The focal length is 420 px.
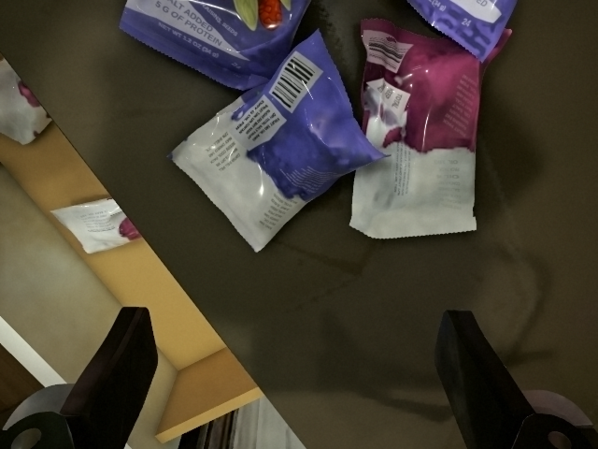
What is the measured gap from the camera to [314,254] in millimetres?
264

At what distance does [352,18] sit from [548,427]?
199 millimetres

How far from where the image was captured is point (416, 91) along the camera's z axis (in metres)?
0.210

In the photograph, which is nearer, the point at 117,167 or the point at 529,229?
the point at 117,167

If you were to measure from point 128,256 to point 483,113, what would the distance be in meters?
0.367

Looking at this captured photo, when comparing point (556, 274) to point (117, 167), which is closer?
point (117, 167)

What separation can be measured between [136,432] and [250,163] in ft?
1.022

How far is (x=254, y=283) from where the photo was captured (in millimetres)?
270

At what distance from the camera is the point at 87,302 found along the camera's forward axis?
418 mm

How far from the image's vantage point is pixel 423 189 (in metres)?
0.224

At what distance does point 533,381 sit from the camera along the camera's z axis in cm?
30.6

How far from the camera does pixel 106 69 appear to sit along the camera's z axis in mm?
221

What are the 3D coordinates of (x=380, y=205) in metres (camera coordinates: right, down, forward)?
(0.045, -0.011, 0.232)

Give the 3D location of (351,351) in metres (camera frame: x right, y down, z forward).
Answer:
(0.037, 0.088, 0.292)

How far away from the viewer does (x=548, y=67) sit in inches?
8.92

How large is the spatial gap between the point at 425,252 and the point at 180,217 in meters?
0.154

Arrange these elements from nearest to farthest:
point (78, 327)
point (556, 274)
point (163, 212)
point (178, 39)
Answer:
point (178, 39), point (163, 212), point (556, 274), point (78, 327)

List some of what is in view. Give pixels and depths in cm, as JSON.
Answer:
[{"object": "snack pack", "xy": [278, 176], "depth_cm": 22.3}]
